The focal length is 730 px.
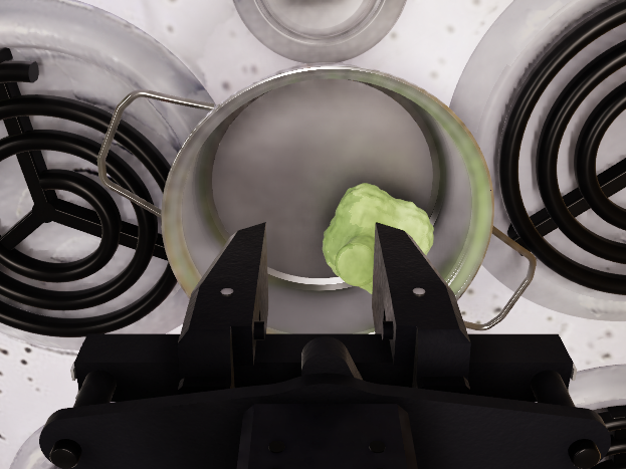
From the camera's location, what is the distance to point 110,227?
25.0 centimetres

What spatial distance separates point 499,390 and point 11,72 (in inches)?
6.79

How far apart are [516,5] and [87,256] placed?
0.545ft

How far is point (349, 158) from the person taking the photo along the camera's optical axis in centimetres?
24.4

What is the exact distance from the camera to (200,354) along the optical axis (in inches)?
5.52

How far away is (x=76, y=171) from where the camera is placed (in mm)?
255

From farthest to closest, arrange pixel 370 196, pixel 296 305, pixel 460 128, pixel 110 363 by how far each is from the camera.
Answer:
pixel 296 305 > pixel 370 196 > pixel 460 128 > pixel 110 363

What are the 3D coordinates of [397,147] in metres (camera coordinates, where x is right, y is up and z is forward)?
(0.028, 0.029, 0.243)

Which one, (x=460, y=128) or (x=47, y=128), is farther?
(x=47, y=128)

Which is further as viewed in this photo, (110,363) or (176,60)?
(176,60)

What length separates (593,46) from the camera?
226 millimetres

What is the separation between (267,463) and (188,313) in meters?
0.043

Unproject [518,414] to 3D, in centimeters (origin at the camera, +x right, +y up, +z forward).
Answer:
(3.6, -3.2, 13.0)

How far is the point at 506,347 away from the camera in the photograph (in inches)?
5.96

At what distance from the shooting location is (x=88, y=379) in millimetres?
145

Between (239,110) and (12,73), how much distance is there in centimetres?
7.1

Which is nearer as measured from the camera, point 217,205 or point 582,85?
point 582,85

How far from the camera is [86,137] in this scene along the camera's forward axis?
0.249 metres

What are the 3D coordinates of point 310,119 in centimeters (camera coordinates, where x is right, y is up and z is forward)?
(-0.1, 3.7, 23.7)

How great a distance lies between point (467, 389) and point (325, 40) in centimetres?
12.8

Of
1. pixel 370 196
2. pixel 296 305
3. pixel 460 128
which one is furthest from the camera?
pixel 296 305

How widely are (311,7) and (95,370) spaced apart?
0.125 metres

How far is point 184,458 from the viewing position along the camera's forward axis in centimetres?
13.4
